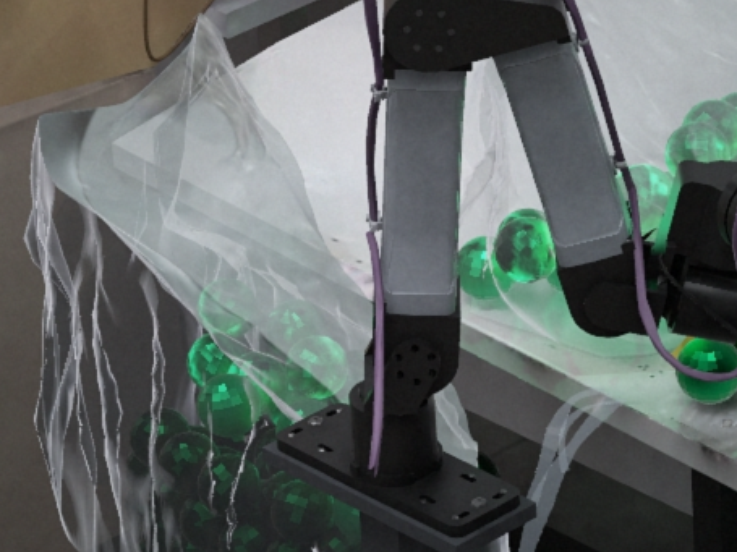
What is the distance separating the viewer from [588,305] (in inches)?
116.94

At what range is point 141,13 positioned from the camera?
12.366 feet

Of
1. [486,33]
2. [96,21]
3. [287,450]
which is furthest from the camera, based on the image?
[96,21]

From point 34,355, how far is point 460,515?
904mm

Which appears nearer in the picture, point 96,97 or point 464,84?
point 464,84

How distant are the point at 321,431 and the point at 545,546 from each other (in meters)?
0.486

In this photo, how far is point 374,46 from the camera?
291.3 cm

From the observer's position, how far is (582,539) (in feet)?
14.440

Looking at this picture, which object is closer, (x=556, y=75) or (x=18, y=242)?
(x=556, y=75)

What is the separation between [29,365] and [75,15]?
1.101ft

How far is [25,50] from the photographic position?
368.8 centimetres

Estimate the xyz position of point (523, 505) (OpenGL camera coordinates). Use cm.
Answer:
(11.2, -16.6, -303.2)

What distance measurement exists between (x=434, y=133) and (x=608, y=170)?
126 mm

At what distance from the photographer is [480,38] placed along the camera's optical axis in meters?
2.867

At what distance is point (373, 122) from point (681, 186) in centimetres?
22.1

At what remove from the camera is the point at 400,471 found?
3.045m

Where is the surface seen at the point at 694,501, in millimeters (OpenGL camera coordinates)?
(334, -231, -4311)

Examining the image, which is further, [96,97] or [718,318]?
[96,97]

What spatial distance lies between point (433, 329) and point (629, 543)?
144.1 centimetres

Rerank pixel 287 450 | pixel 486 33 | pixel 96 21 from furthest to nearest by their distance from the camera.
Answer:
pixel 96 21, pixel 287 450, pixel 486 33

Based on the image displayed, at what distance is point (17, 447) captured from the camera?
3852 mm

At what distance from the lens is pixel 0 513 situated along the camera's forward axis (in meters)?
3.867

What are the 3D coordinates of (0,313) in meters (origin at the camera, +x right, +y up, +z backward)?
(-0.332, -0.034, -3.787)
